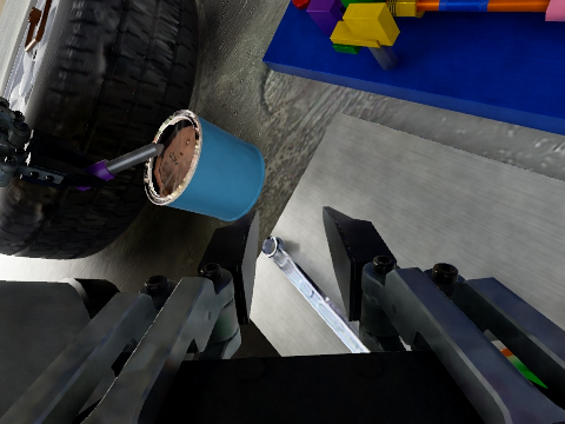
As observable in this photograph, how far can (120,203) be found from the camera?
43.0cm

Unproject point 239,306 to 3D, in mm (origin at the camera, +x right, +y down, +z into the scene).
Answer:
(-13, 28, 87)

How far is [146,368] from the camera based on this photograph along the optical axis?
43 millimetres

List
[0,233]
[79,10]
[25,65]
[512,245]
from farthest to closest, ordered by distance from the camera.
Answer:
[25,65]
[0,233]
[79,10]
[512,245]

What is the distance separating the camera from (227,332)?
7.7 centimetres

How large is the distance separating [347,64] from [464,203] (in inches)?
6.12

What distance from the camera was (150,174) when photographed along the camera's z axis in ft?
1.049

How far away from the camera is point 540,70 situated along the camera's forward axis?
178mm

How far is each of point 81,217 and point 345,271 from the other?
1.461 ft

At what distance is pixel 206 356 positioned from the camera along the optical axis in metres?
0.074

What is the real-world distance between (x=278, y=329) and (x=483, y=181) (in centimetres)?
18.4

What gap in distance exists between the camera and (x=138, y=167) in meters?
0.413

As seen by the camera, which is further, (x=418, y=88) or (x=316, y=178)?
(x=316, y=178)

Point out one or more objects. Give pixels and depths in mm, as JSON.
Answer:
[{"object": "blue tin", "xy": [194, 170], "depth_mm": 266}, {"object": "silver ring spanner", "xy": [326, 312], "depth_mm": 214}, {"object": "punch", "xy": [105, 171], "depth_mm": 263}]

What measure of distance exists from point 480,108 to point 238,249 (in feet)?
0.645

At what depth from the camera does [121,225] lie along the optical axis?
45.9 cm

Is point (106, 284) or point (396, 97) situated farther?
point (106, 284)

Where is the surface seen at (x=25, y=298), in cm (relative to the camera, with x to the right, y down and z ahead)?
(-25.8, 8.7, 29.0)
